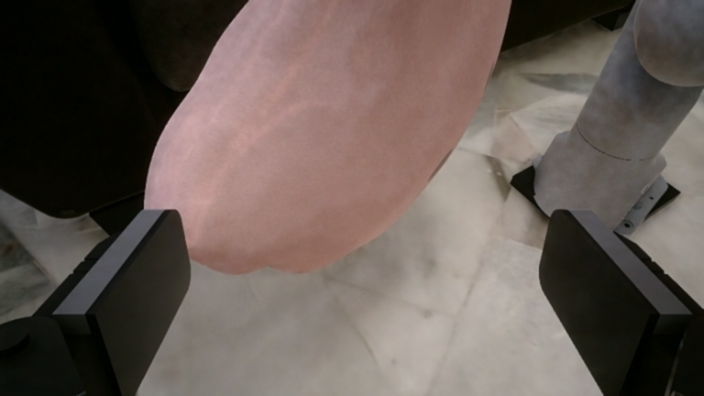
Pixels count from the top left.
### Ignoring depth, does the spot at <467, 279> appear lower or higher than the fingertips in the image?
Lower

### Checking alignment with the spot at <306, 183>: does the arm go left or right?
Left

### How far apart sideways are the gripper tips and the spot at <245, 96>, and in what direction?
2.3 inches to the left

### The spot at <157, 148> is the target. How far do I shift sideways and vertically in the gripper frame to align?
4.1 inches to the left, 1.0 inches down

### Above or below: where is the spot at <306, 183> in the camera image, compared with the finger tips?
Above

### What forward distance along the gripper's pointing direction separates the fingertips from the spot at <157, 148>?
4.9 inches

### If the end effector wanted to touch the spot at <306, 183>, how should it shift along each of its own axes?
1.1 inches to the left, 2.0 inches down, 5.4 inches forward

